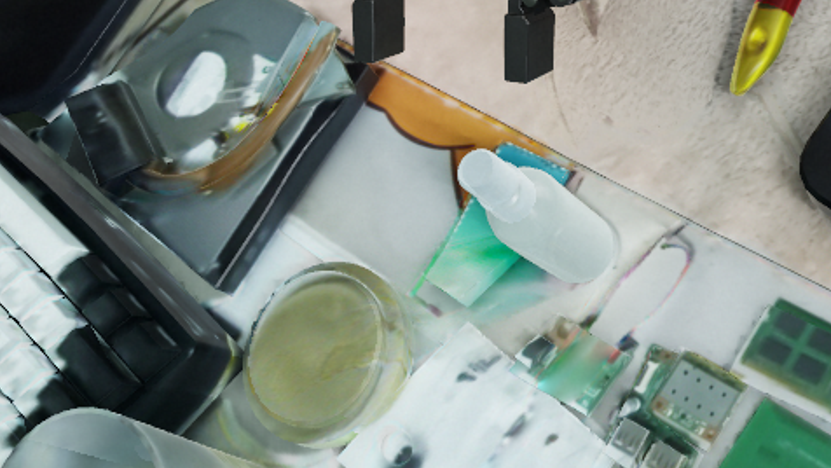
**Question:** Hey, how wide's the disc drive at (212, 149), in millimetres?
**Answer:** 138 mm.

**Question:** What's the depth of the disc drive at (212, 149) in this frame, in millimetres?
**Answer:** 601 mm.

